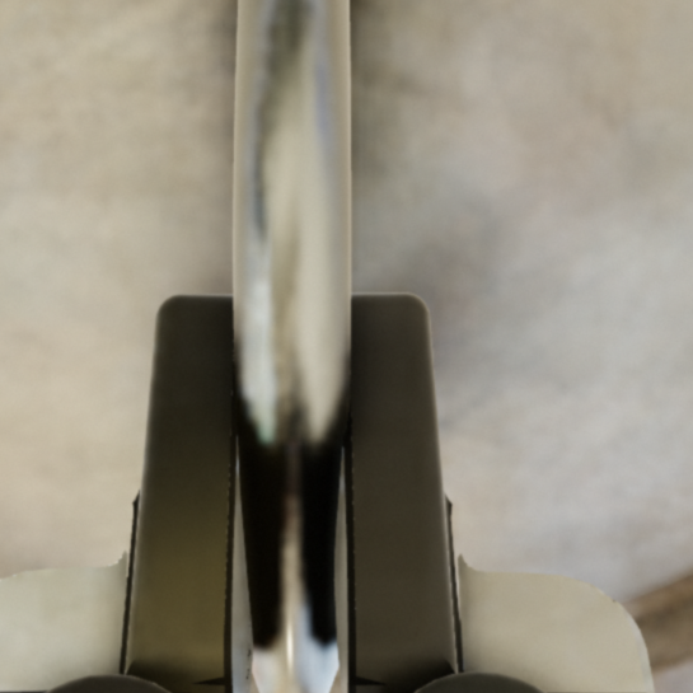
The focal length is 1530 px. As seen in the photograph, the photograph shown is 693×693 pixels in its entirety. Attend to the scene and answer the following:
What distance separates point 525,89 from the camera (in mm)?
139

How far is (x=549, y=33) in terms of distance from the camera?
13.6cm

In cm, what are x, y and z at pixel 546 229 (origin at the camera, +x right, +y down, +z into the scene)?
(1.9, -1.1, 14.9)

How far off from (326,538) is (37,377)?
6.2 centimetres

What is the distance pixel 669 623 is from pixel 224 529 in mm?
112

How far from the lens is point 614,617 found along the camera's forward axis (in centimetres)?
10.1

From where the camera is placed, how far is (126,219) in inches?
5.82

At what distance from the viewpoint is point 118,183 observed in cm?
14.5

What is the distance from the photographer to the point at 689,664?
19.8 cm

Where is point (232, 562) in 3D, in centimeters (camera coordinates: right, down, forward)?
(-0.8, 1.4, 10.1)

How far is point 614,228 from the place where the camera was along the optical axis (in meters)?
0.150

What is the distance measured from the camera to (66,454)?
17.1 cm

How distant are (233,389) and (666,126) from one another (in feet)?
0.177

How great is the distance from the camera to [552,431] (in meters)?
0.169

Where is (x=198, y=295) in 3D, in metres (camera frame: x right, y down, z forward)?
(-0.012, -0.004, 0.121)
